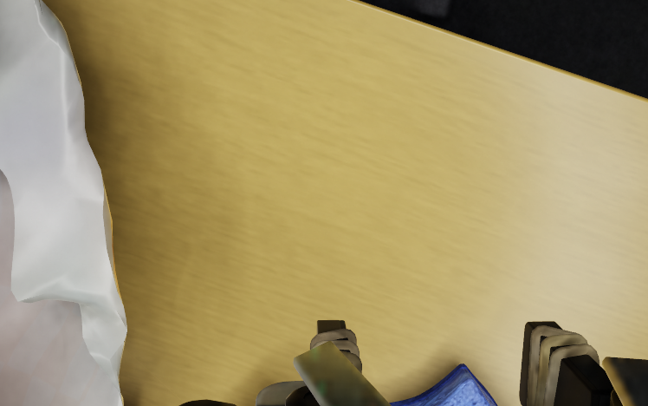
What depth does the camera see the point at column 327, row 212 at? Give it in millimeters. Depth: 387 millimeters.
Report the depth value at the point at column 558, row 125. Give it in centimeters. It's 38.1 centimeters away.
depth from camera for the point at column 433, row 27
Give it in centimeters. It's 37.2 centimeters away.
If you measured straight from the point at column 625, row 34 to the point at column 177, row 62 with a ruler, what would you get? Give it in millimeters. They're about 1220 millimeters apart.
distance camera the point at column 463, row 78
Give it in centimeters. The depth is 37.6 centimeters.
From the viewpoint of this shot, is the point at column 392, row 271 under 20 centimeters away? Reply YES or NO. NO.
